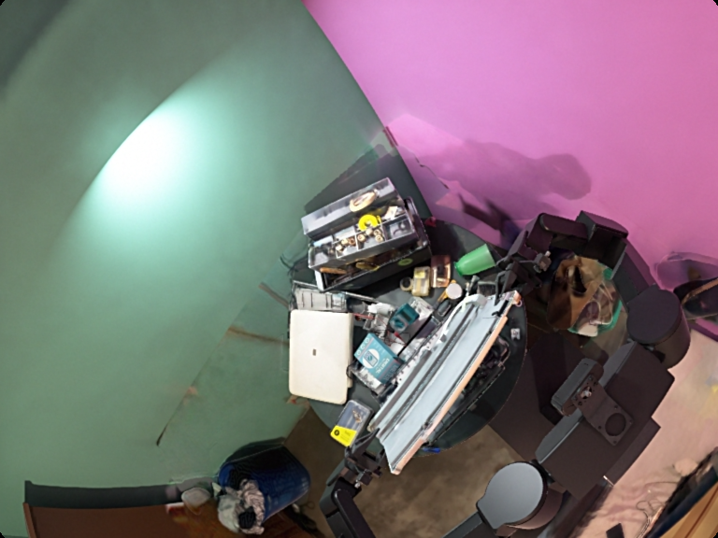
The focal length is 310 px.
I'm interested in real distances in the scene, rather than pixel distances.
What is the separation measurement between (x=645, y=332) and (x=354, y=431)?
90.9 centimetres

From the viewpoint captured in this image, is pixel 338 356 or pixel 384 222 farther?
pixel 338 356

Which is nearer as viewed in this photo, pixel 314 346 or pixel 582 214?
pixel 582 214

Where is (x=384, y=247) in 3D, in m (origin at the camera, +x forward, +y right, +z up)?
(1.024, 0.086, 0.074)

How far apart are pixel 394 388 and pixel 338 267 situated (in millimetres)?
493

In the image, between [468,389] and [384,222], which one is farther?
[384,222]

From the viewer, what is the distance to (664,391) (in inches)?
11.64

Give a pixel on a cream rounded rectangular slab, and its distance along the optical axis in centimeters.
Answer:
(315, 364), 112.7 centimeters

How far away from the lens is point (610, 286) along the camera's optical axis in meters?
1.102

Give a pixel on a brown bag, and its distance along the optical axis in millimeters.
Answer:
(563, 306), 1102 millimeters

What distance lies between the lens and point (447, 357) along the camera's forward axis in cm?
64.8

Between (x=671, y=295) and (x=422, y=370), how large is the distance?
0.581 m

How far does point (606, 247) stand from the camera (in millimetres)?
614

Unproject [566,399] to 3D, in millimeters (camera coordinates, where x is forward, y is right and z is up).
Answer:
(350, 304, -191)

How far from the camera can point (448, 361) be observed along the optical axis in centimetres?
64.0

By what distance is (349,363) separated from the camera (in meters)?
1.077

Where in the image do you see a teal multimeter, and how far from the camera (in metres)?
(402, 320), 0.999 metres

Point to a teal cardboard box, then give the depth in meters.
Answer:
(375, 355), 1.023 meters

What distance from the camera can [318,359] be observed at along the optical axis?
1.125m

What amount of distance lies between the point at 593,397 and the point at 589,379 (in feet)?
0.118

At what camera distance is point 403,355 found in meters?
1.033
